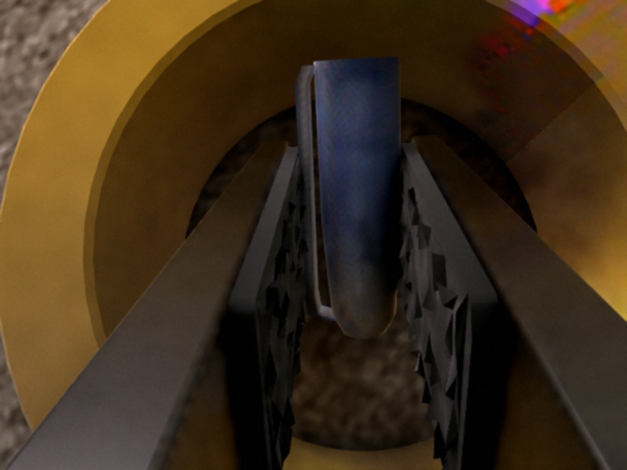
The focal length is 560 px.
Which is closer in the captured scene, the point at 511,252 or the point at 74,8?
the point at 511,252

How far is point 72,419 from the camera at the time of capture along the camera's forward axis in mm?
29

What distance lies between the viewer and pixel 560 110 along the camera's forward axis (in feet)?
0.29

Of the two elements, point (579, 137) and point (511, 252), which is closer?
point (511, 252)

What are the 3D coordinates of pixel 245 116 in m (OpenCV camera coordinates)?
(-0.014, -0.024, 0.115)

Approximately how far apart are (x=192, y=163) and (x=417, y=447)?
0.233 ft

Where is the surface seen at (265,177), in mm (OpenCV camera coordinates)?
(-6, -7, 69)

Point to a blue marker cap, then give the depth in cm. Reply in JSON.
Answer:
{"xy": [368, 299], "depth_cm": 8.5}

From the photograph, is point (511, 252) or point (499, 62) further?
point (499, 62)

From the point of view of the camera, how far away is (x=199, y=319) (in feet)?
0.12

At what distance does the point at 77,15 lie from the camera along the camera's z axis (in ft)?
0.43

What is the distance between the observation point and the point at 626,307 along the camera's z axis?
0.260 ft

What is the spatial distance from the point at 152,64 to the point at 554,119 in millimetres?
64

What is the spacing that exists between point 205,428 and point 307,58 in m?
0.08

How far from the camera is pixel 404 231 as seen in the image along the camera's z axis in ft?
0.28

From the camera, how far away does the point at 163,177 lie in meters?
0.10

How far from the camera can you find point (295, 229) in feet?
0.24
